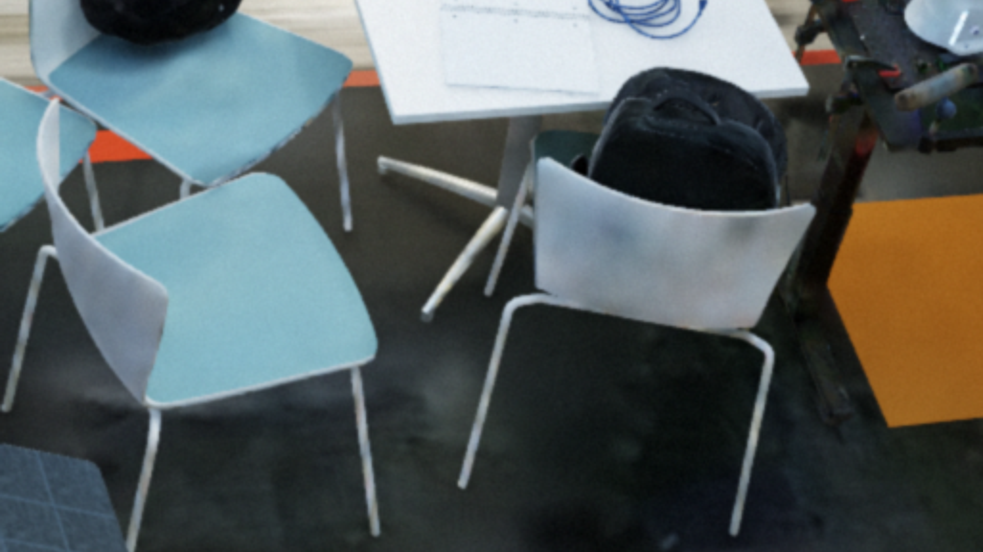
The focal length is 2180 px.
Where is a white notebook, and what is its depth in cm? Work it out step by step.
Pixel: (543, 6)
Endpoints: (440, 16), (589, 16)
Span in pixels = 589 - 440 = 149 px
Actual span ~ 27.3 cm
Depth = focal length * actual span / span in pixels = 2180 * 27.3 / 149 = 399.4 cm
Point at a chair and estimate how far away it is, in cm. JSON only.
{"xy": [296, 313], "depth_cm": 364.6}
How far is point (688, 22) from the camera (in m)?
3.983
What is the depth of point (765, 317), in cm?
446.6
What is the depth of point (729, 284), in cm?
368.1
